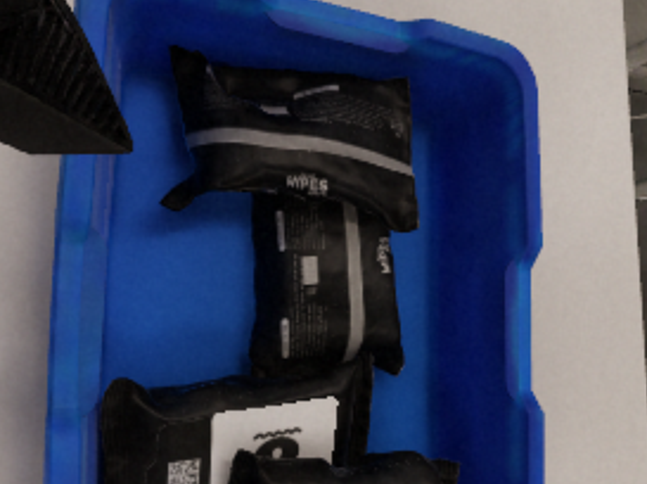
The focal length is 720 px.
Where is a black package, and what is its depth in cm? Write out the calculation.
Position in the image: (340, 257)
Edges: (253, 284), (395, 284)
Size in pixels = 395 - 253 = 142 px
Real size: about 7.6 cm
Distance from the camera = focal length * real size / size in pixels = 720 * 7.6 / 142 = 38.5 cm
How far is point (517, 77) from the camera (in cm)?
40.3
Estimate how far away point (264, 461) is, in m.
0.343
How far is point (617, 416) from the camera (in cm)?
52.6
